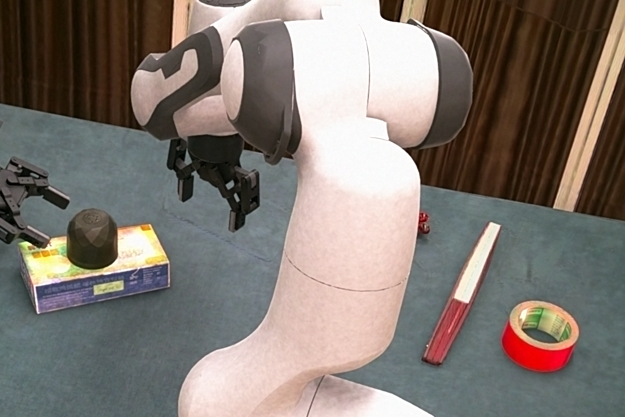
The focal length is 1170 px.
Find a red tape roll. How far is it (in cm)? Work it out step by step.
Pixel: (548, 319)
Edge pixels: (507, 322), (572, 350)
Span in the image = √((572 - 507)² + (350 - 322)²) = 71 px
Physical span ≈ 9.9 cm
Distance from the camera = focal length · physical span / span in the image = 1170 · 9.9 / 71 = 163.1 cm
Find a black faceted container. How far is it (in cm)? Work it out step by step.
Pixel: (101, 253)
Edge pixels: (92, 208), (92, 269)
Span in the image = 269 - 208 = 61 px
Physical span ≈ 8.8 cm
Distance from the camera = focal length · physical span / span in the image = 1170 · 8.8 / 61 = 168.8 cm
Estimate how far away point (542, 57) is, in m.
2.159
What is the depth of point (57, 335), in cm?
165.4
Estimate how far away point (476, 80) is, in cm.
230.3
